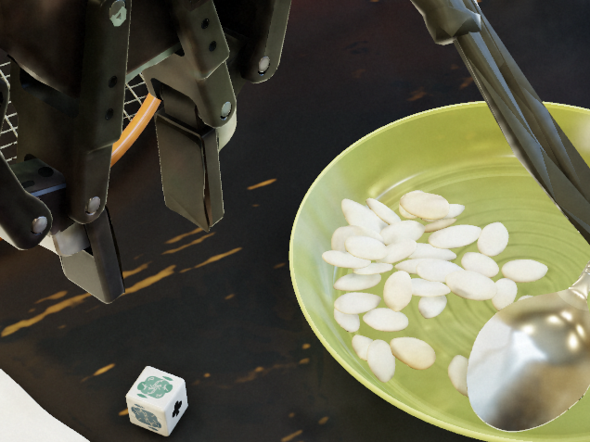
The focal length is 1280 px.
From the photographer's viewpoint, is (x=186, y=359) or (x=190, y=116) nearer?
(x=190, y=116)

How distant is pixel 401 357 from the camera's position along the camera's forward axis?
1.557ft

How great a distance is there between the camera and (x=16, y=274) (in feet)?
1.69

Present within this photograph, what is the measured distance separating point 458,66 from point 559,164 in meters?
0.41

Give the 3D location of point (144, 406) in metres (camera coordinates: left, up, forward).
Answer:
(0.052, -0.065, 0.446)

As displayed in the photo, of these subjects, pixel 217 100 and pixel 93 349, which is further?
pixel 93 349

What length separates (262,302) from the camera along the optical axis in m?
0.50

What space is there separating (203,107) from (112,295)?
0.06m

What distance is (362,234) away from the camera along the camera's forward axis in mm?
516

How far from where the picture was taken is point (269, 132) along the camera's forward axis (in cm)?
57.8

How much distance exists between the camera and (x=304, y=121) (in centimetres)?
58.3

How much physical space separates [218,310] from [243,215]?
5.5 centimetres

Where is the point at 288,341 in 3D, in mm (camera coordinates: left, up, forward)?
(3, -46, 487)

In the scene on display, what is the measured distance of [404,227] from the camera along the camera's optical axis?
521 mm

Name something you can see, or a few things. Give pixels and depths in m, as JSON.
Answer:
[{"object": "small white die", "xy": [157, 414], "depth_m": 0.446}, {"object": "pumpkin seed", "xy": [425, 303], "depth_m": 0.493}, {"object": "silver spoon", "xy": [505, 377], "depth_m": 0.459}]

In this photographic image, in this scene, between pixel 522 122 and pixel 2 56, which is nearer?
pixel 522 122

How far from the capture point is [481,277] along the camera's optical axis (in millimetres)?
500

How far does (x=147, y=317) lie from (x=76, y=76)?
0.19 metres
